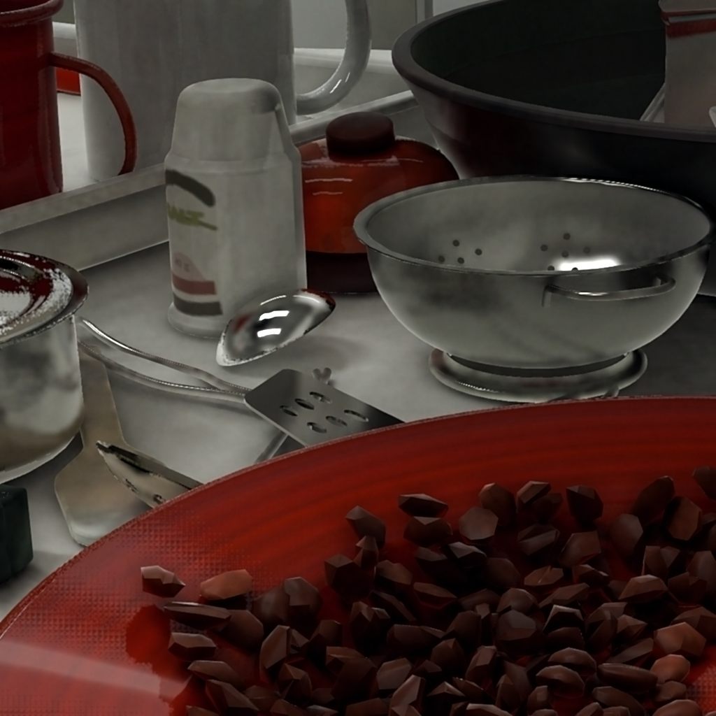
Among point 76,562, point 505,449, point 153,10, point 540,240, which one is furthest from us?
point 153,10

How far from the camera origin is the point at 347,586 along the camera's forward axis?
36.8cm

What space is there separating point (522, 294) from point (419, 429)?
6.9 cm

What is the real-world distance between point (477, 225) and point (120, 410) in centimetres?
12.1

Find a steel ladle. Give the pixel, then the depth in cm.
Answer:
[259, 322], 53.0 cm

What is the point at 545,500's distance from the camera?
39.1cm

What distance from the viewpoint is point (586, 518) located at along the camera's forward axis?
1.311ft

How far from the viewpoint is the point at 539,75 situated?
2.516 ft

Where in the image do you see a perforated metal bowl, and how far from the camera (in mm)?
(573, 295), 463 mm

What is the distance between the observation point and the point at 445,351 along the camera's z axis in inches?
19.99

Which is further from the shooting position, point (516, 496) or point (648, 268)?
point (648, 268)

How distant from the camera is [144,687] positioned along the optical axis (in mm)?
334

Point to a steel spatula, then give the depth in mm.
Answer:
[284,402], 484 mm

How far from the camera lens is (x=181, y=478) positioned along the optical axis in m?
0.450

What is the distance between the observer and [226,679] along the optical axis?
0.336 metres

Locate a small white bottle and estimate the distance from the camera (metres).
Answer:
(231, 250), 0.556 metres

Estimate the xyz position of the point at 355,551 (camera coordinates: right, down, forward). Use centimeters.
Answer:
(0.0, 3.7, 37.7)

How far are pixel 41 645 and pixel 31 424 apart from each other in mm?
130

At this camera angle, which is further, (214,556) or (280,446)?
(280,446)

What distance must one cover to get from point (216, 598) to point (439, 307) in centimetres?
14.9

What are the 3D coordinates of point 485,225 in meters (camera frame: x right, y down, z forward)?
(0.037, -0.038, 0.562)
